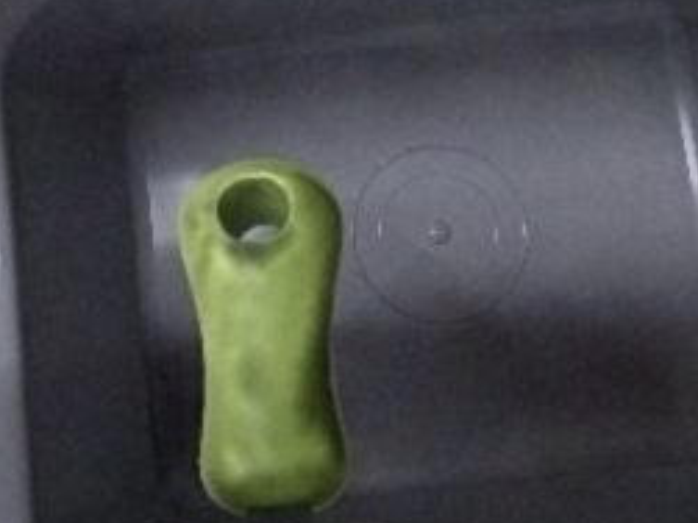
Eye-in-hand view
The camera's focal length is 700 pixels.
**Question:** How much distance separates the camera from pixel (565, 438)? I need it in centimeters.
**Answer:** Roughly 24.2cm

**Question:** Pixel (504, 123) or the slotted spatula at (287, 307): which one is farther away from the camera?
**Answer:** Pixel (504, 123)

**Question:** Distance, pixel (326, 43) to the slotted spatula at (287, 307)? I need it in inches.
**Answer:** Roughly 6.1in

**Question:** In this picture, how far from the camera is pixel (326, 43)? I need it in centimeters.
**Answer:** Roughly 22.2cm

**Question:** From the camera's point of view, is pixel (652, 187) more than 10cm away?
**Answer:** Yes

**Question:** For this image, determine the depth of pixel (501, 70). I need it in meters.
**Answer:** Roughly 0.232m

